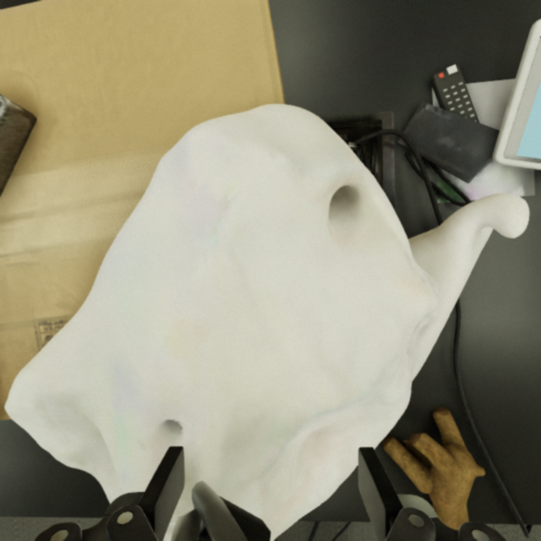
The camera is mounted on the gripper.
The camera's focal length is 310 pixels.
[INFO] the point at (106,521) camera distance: 110 millimeters
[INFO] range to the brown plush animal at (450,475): 438 millimeters
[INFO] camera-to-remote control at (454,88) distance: 478 millimeters
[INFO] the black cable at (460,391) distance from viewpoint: 495 millimeters
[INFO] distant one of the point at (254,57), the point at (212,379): The point at (254,57)
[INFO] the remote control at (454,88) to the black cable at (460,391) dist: 479 millimeters
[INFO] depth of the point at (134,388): 179 millimeters
